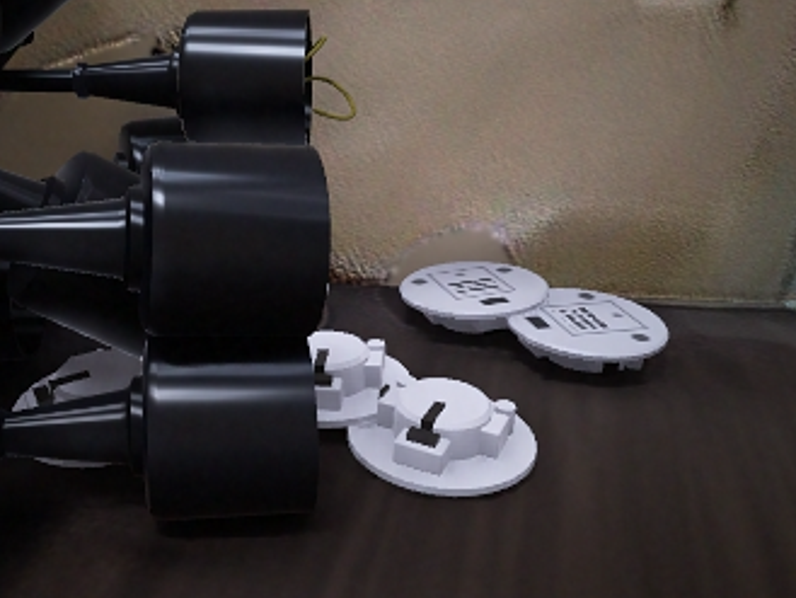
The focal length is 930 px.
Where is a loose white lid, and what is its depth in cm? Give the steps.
Pixel: (468, 451)
Opposite edges: (377, 416), (531, 467)
Apparent size = √((531 − 377)² + (467 − 416)²) = 162 px
Actual size ≈ 3.2 cm
Distance = focal length × actual size ÷ apparent size = 930 × 3.2 ÷ 162 = 18.4 cm
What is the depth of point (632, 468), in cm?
18.7
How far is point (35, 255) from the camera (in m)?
0.15
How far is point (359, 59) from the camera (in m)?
0.24
